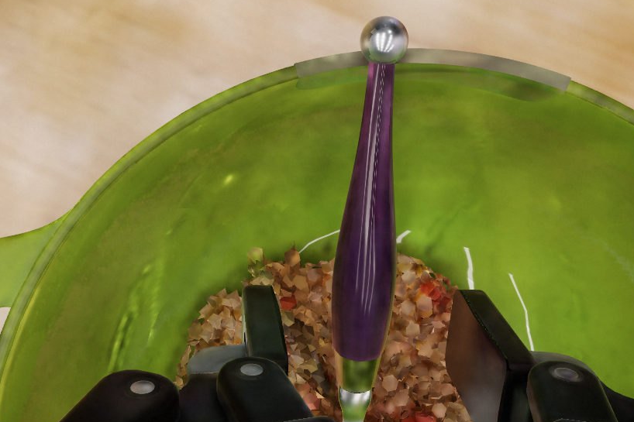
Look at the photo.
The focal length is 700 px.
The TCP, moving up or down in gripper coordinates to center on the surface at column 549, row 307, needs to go 17 millimetres down.
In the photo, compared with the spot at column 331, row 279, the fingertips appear lower.
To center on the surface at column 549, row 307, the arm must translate right.
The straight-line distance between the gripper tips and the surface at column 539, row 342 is 84 millimetres.
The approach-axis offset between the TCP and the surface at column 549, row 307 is 43 millimetres.
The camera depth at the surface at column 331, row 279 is 223 millimetres.
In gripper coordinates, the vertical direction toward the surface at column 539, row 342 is down.
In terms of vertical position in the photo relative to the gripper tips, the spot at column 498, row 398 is further down.
